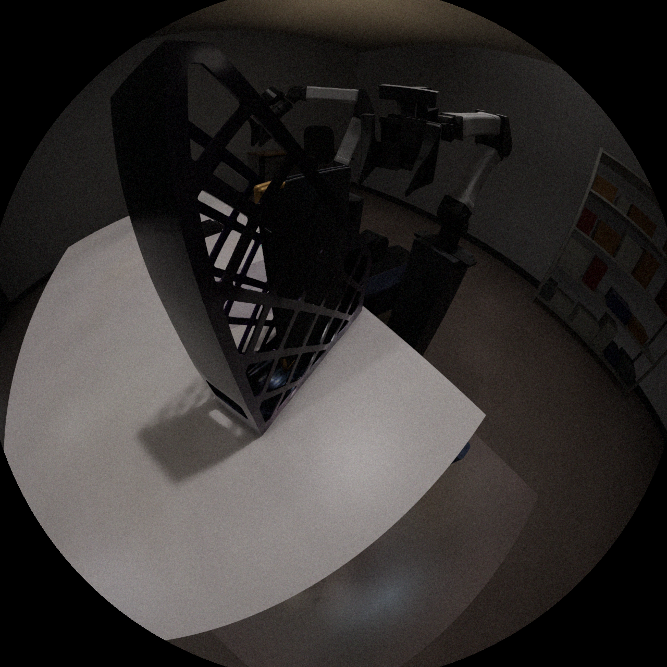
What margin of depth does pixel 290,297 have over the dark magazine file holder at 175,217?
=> 16.2 centimeters
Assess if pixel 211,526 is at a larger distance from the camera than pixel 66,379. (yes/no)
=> No
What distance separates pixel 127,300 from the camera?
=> 36.2 centimeters
